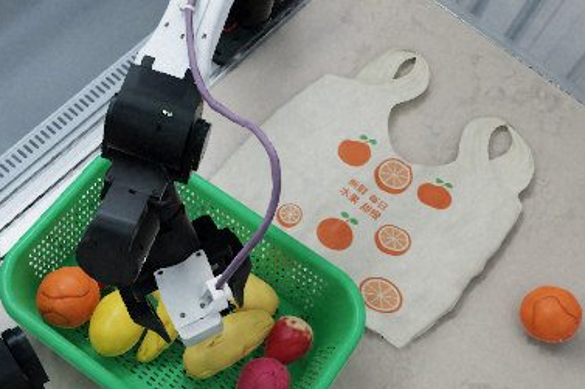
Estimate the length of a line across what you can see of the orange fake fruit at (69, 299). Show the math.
Physical size: about 7.0 cm
Opposite edges: (46, 276), (89, 319)
Apparent size = sqrt((89 - 46)^2 + (319 - 276)^2) = 61 px
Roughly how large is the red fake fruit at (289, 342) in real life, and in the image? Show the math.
Physical size: about 5.6 cm
Opposite edges: (289, 316), (289, 364)
Apparent size = 364 - 316 = 48 px
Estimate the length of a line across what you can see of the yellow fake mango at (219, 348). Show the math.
Physical size: about 11.7 cm
Opposite edges: (188, 375), (265, 311)
Apparent size = sqrt((265 - 188)^2 + (375 - 311)^2) = 100 px
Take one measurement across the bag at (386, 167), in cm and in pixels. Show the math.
Physical size: about 34.9 cm
Opposite edges: (310, 83), (480, 272)
Apparent size = sqrt((480 - 310)^2 + (272 - 83)^2) = 254 px
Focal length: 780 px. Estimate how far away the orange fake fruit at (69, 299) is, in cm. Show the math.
Depth = focal length * physical size / apparent size = 780 * 7.0 / 61 = 89.5 cm
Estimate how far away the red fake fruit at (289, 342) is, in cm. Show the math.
Depth = focal length * physical size / apparent size = 780 * 5.6 / 48 = 91.0 cm
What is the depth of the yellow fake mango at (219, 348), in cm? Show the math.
Depth = focal length * physical size / apparent size = 780 * 11.7 / 100 = 91.3 cm
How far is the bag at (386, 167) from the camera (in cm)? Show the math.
Depth = focal length * physical size / apparent size = 780 * 34.9 / 254 = 107.2 cm
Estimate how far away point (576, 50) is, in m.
1.194
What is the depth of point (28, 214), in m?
1.015
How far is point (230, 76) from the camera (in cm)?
112.6
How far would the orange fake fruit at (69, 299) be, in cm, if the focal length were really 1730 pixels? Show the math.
Depth = focal length * physical size / apparent size = 1730 * 7.0 / 61 = 198.5 cm
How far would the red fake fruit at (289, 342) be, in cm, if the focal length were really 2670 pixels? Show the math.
Depth = focal length * physical size / apparent size = 2670 * 5.6 / 48 = 311.5 cm
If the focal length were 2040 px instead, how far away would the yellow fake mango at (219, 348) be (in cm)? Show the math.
Depth = focal length * physical size / apparent size = 2040 * 11.7 / 100 = 238.7 cm
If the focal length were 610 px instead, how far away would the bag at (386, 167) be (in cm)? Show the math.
Depth = focal length * physical size / apparent size = 610 * 34.9 / 254 = 83.8 cm
